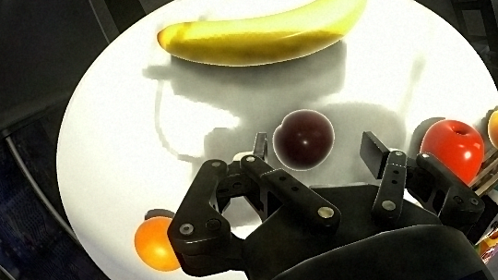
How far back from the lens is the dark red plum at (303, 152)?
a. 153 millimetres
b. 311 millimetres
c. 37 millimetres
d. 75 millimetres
a
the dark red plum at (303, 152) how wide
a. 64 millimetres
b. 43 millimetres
b
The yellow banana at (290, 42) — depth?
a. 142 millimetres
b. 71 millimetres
a
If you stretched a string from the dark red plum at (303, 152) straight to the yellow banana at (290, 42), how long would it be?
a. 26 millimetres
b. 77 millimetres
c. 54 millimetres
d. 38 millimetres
b
